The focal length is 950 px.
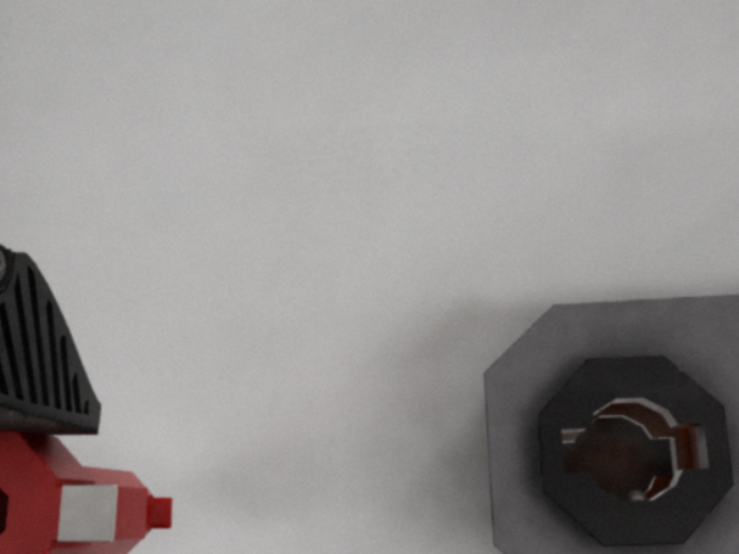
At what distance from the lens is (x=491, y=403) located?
8.94 inches

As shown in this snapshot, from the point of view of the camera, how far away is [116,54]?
31.6cm

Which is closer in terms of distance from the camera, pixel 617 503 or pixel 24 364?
pixel 24 364

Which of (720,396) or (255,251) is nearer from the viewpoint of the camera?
(720,396)

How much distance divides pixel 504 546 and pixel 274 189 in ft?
0.436

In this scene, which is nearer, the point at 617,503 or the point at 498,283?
the point at 617,503

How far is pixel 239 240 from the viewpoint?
29.4 cm

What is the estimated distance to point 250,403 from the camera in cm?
28.0

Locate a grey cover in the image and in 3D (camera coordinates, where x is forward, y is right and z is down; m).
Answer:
(636, 354), at (0.225, 0.064, 0.019)

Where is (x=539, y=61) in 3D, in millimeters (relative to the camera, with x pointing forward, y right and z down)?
(295, 54, -68)

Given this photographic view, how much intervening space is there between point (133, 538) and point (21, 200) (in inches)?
6.24

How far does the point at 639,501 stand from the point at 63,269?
0.610 ft

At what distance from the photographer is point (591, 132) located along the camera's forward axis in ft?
0.943

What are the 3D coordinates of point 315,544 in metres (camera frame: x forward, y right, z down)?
(0.268, -0.015, 0.075)

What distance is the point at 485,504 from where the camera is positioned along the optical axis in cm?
26.4

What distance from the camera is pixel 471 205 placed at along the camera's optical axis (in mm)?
287

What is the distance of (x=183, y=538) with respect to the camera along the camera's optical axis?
0.273m

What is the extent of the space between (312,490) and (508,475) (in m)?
0.071
